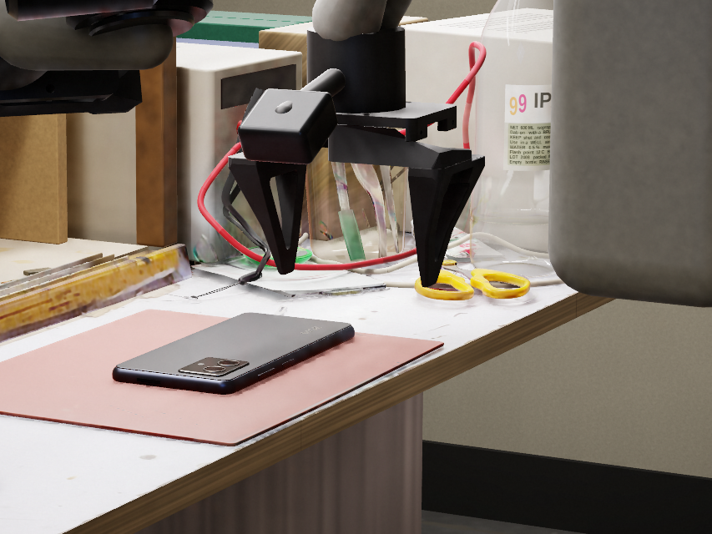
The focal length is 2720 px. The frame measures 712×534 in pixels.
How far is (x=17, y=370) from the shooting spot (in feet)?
5.139

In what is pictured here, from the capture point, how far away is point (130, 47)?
1055mm

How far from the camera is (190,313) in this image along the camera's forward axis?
1.723 metres

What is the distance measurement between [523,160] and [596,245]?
0.679 metres

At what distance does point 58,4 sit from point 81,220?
3.005 ft

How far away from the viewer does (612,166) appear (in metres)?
1.144

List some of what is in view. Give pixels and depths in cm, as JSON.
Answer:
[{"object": "smartphone", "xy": [316, 346], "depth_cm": 160.8}, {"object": "red mat", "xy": [55, 376], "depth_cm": 155.3}, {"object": "red cable", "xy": [472, 79], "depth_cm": 179.8}, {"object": "yellow scissors", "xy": [477, 276], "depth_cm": 180.6}]

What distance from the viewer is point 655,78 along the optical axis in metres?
1.129

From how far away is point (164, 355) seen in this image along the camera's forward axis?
1568mm

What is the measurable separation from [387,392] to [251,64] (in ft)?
1.260

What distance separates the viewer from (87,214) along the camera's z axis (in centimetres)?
190.4

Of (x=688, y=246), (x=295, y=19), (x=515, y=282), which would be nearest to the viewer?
(x=688, y=246)

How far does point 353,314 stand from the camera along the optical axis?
1.735 m

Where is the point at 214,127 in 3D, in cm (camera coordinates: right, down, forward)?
(-9.5, -9.4, 184.0)

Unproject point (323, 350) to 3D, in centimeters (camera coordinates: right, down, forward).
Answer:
(-1.9, 5.0, 161.7)

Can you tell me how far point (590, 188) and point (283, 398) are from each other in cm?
39.8

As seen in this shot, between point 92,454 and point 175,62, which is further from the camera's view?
point 175,62

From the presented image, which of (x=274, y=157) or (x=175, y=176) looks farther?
(x=175, y=176)
